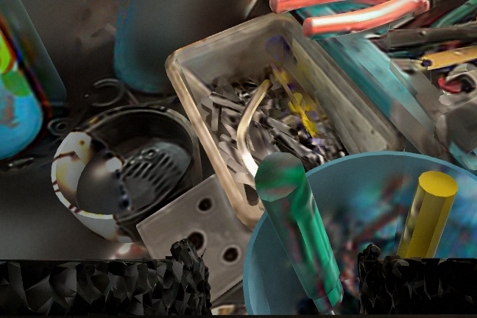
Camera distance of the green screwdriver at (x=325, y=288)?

The green screwdriver at (x=325, y=288) lies at roughly 24.2cm from the camera.

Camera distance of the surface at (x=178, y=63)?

The surface at (x=178, y=63) lies at roughly 41.4cm from the camera.

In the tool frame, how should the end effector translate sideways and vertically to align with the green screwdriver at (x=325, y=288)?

To center the green screwdriver at (x=325, y=288) on the tool axis, the gripper moves 1.9cm right and 5.7cm down.

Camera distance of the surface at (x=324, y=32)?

The surface at (x=324, y=32) lies at roughly 37.7cm from the camera.

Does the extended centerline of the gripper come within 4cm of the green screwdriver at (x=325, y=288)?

no

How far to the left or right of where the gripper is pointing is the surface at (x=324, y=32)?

Centering the tool tip on the surface at (x=324, y=32) calls for a sideways translation of 2.8cm right.

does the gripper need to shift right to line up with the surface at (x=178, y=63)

no

